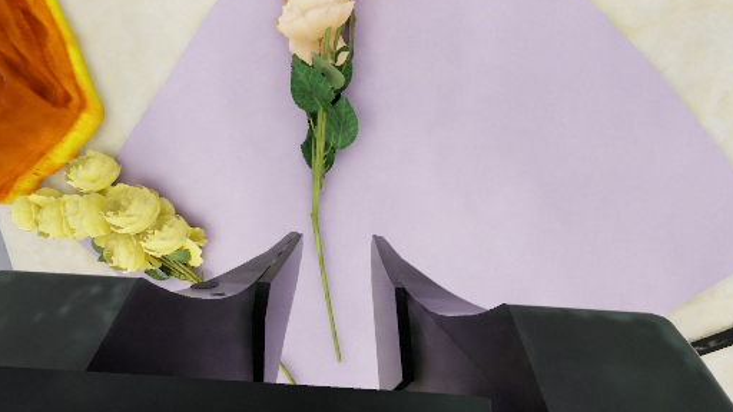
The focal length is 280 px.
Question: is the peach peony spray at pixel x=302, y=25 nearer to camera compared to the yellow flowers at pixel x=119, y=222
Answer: yes

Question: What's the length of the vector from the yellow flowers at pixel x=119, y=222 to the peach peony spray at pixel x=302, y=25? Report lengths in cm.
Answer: 26.3

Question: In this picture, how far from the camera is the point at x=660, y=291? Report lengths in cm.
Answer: 30.7

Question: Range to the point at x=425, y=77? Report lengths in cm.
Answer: 27.7

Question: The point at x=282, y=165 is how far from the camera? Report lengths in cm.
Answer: 30.1

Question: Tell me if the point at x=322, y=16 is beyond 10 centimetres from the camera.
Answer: yes

